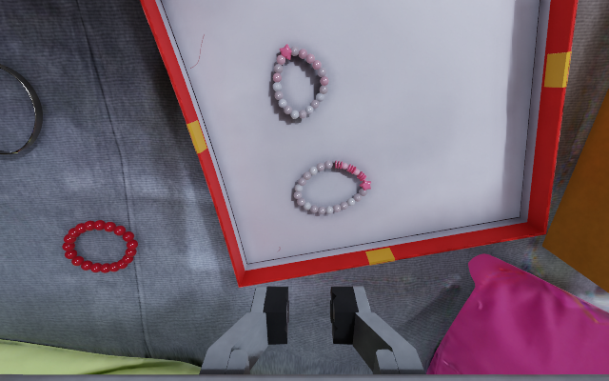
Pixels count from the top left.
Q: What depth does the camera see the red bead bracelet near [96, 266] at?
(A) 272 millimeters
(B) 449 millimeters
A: A
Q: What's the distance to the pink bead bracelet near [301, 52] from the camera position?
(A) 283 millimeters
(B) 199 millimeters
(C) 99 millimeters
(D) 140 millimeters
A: B
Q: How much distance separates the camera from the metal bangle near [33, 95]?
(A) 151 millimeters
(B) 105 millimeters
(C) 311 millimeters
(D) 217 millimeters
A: D
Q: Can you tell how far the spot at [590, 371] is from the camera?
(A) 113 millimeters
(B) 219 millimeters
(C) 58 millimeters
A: B
